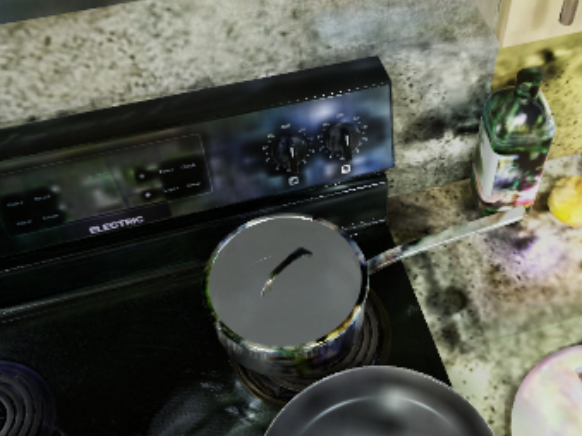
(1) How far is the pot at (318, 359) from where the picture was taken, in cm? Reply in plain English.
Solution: The distance between the camera and the pot at (318, 359) comes out to 104.6 cm.
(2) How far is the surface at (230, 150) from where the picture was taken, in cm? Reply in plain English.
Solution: The distance between the camera and the surface at (230, 150) comes out to 102.7 cm.
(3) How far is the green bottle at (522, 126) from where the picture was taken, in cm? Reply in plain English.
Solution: The distance between the camera and the green bottle at (522, 126) comes out to 111.9 cm.
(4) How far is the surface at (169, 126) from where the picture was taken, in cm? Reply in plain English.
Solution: The distance between the camera and the surface at (169, 126) comes out to 99.0 cm.
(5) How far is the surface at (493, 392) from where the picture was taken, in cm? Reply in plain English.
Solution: The distance between the camera and the surface at (493, 392) comes out to 111.3 cm.
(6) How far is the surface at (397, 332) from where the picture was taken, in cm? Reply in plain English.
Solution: The distance between the camera and the surface at (397, 332) comes out to 112.3 cm.
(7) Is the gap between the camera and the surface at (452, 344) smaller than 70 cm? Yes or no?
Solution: No.
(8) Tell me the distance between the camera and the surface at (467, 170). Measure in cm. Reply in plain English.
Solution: The camera depth at the surface at (467, 170) is 133.1 cm.
